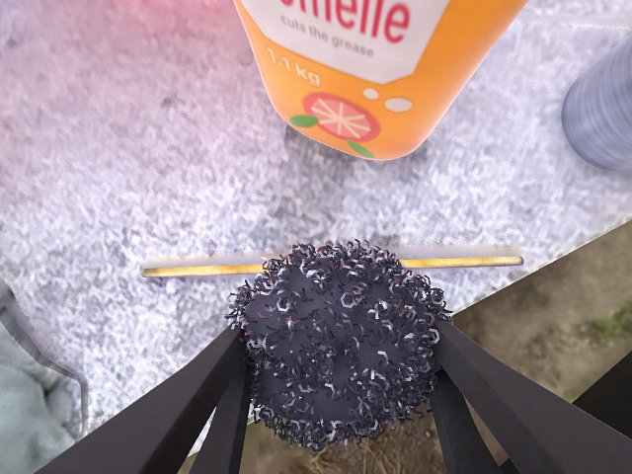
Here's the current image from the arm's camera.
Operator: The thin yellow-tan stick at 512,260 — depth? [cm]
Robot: ~19.9 centimetres
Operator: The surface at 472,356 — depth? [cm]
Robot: ~7.5 centimetres
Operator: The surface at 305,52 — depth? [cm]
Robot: ~12.3 centimetres
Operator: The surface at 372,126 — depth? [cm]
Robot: ~15.8 centimetres
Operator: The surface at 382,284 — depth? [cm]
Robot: ~9.6 centimetres
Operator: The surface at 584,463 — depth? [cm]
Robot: ~4.7 centimetres
